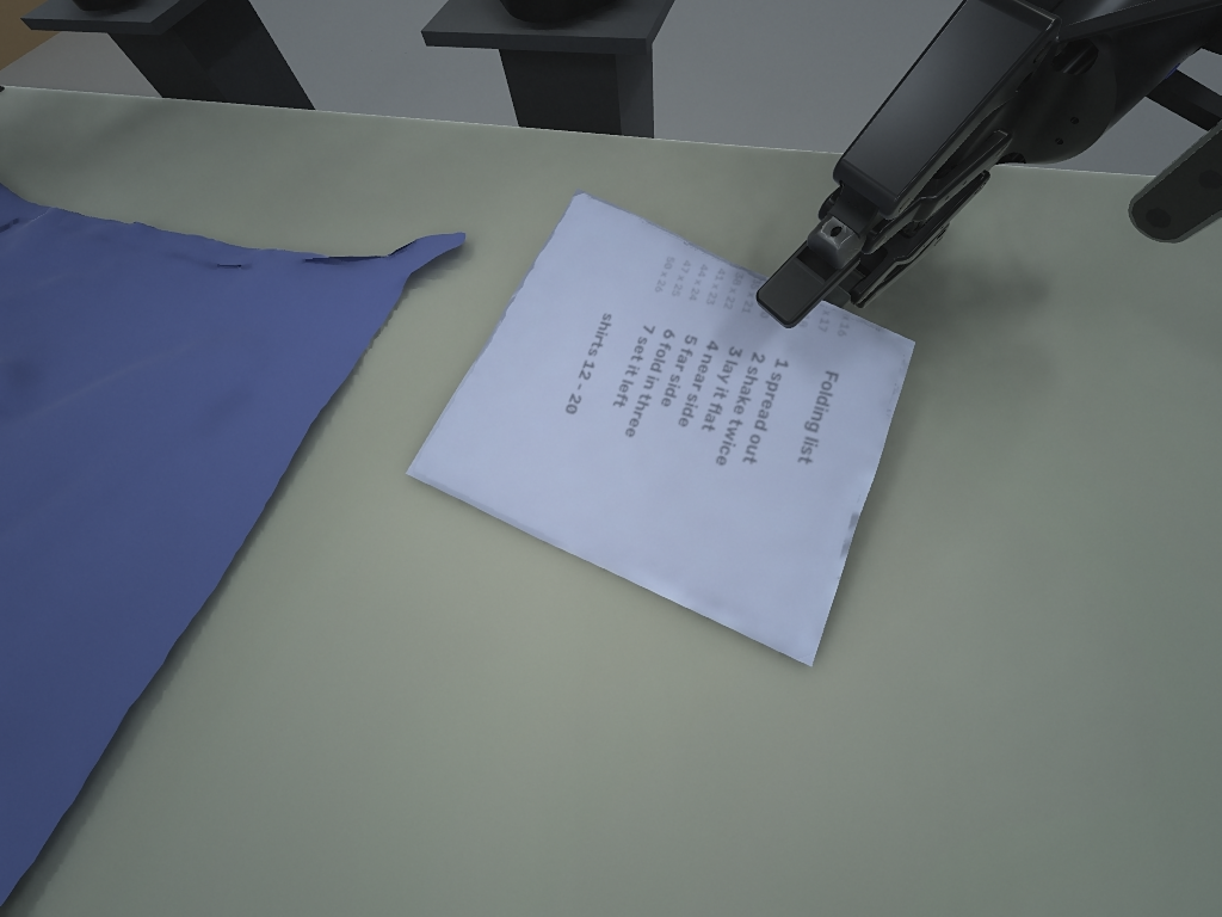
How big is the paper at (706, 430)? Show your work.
True size: about 20.6 cm
Opposite edges: (493, 330), (863, 504)
Size in pixels = sqrt((863 - 493)^2 + (504 - 330)^2) = 409 px
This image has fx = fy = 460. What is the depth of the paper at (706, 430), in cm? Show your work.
Distance = focal length * true size / size in pixels = 460 * 20.6 / 409 = 23.2 cm
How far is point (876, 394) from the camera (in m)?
0.214
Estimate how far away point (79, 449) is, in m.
0.283
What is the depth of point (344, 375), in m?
0.290
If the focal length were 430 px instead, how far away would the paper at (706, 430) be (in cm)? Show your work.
Distance = focal length * true size / size in pixels = 430 * 20.6 / 409 = 21.7 cm
